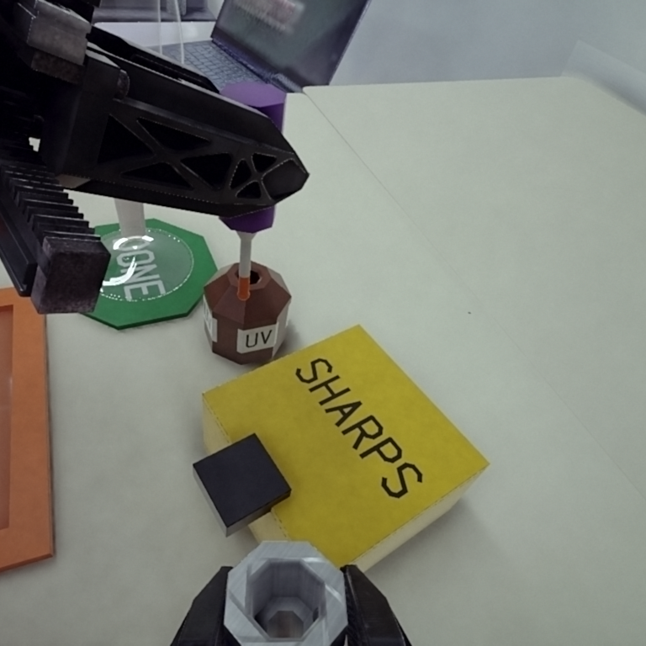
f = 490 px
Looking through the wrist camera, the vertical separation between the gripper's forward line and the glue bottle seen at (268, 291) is 0.032 m up.
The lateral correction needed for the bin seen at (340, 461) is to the right.
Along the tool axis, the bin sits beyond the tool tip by 0.066 m.
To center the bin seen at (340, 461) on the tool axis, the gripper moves 0.021 m right and 0.011 m down.
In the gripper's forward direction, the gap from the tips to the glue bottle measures 0.148 m.
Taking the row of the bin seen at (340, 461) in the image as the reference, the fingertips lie below it.
